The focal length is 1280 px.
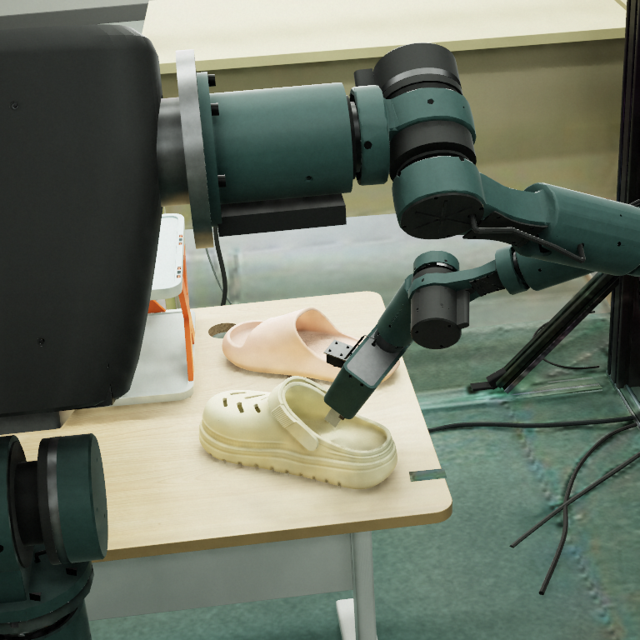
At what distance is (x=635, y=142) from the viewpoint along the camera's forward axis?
8.659 feet

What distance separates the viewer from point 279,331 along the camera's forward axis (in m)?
1.795

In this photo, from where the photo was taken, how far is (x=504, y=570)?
2.393m

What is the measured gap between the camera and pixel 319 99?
104.9 cm

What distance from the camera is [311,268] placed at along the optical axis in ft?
11.878

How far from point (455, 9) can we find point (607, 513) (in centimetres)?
133.5

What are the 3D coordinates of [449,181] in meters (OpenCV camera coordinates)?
(0.104, -0.112, 1.026)

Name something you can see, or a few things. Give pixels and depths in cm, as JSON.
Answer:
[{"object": "cream clog", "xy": [349, 448], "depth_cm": 154.7}]

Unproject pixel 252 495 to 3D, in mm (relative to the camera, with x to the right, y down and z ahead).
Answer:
(-83, 215, 1565)

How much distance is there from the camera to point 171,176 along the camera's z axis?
1041mm

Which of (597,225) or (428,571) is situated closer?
(597,225)

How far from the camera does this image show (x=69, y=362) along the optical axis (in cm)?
100.6

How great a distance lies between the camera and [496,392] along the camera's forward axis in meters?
2.964

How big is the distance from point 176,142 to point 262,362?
0.807 metres

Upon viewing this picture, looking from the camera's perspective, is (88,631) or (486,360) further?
(486,360)

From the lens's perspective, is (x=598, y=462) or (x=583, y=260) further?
(x=598, y=462)

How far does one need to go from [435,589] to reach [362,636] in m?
0.333

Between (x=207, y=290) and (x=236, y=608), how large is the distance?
1.350 meters
